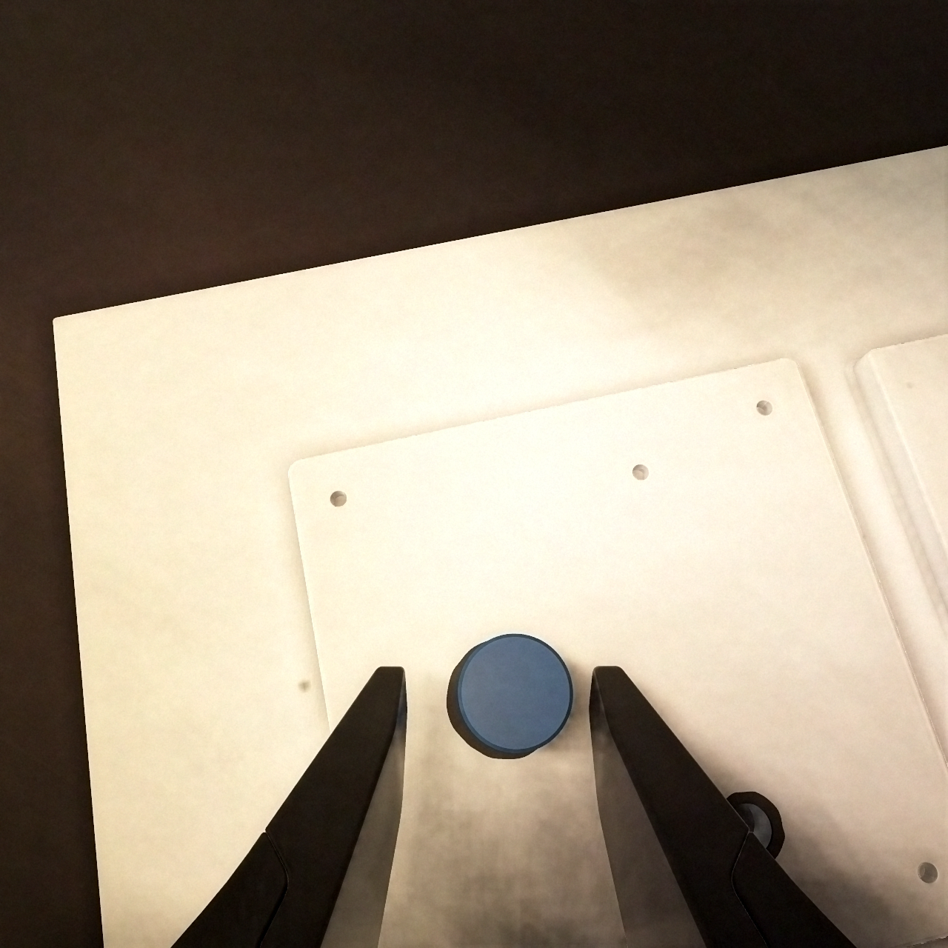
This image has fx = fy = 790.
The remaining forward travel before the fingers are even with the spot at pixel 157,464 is 0.059 m.
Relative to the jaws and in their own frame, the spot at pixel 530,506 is 0.008 m to the right, 0.005 m up and 0.044 m forward.
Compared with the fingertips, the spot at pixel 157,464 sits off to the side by 0.072 m to the left.
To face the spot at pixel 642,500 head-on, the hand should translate 0.030 m to the right and 0.006 m up.
